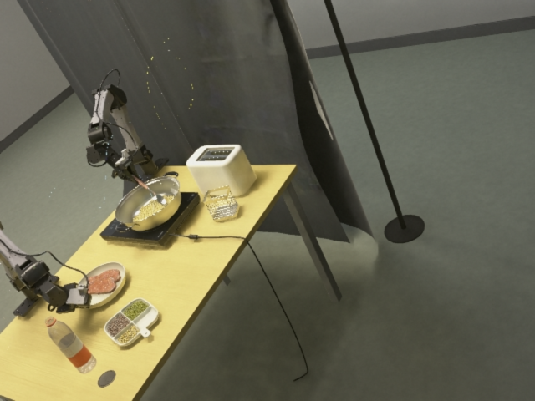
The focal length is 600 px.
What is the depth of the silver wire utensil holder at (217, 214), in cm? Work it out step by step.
Real span ≈ 12.7 cm
Edge pixels: (213, 188), (229, 218)
Span in pixels = √((229 - 213)² + (218 - 188)²) = 34 px
Distance = focal length · real span / span in pixels = 600 · 12.7 / 34 = 224.1 cm
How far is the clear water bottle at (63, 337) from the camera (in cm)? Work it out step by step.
Real span ≈ 22.1 cm
Edge pixels: (46, 317), (91, 370)
Span in pixels = √((91 - 46)² + (370 - 317)²) = 70 px
Distance = focal length · real span / span in pixels = 600 · 22.1 / 70 = 189.4 cm
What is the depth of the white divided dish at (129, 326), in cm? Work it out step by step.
Real span ≈ 16.4 cm
Edge pixels: (113, 341), (153, 306)
Span in pixels = √((153 - 113)² + (341 - 306)²) = 53 px
Distance = focal length · real span / span in pixels = 600 · 16.4 / 53 = 185.7 cm
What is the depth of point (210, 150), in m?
2.364
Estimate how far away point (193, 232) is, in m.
2.240
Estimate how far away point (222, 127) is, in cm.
291.7
